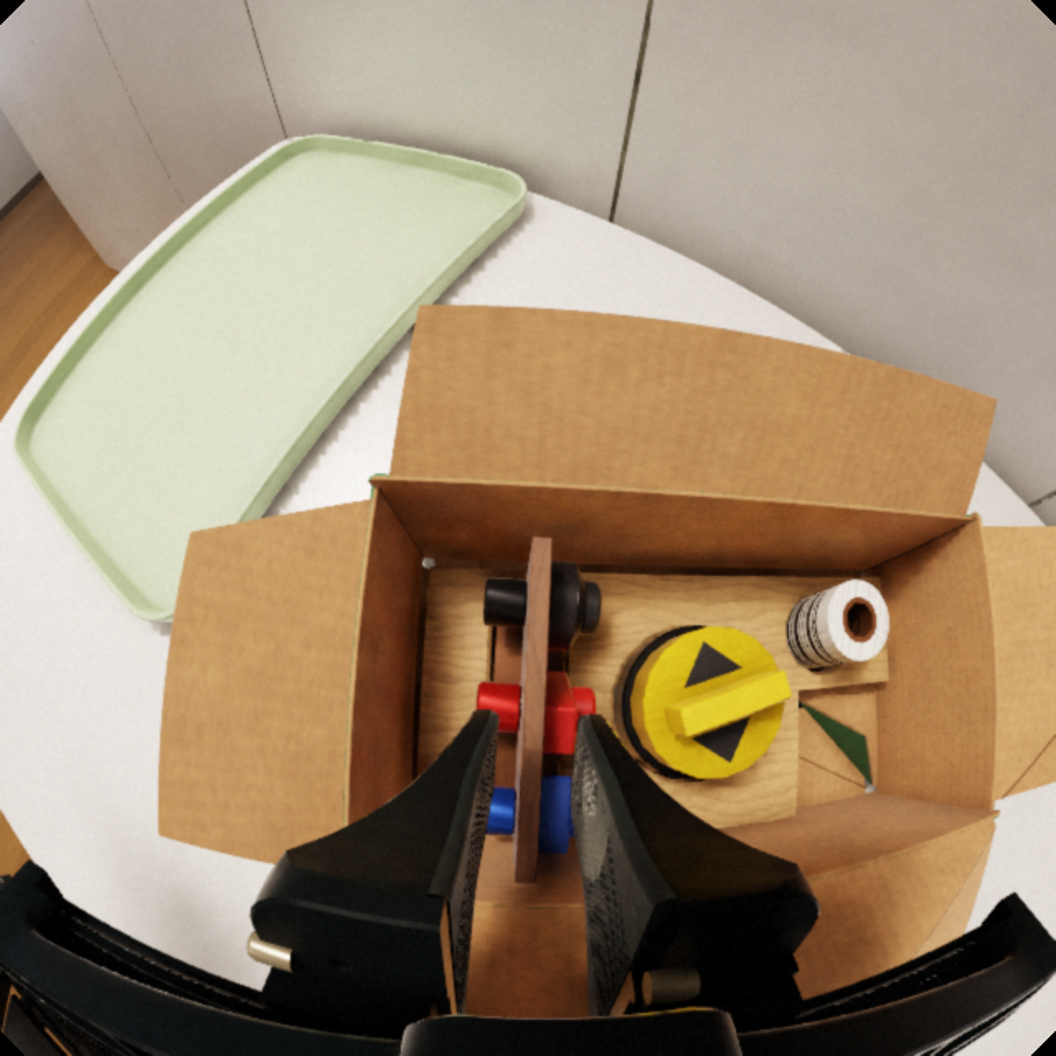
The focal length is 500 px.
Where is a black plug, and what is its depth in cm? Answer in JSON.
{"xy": [505, 594], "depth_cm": 17.3}
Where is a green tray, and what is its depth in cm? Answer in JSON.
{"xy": [352, 231], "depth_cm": 30.4}
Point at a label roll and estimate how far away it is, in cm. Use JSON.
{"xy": [853, 612], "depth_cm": 18.5}
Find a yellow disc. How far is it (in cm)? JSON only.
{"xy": [682, 698], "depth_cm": 16.2}
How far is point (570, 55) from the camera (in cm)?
21.2
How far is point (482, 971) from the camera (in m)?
0.091
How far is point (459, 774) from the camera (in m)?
0.078
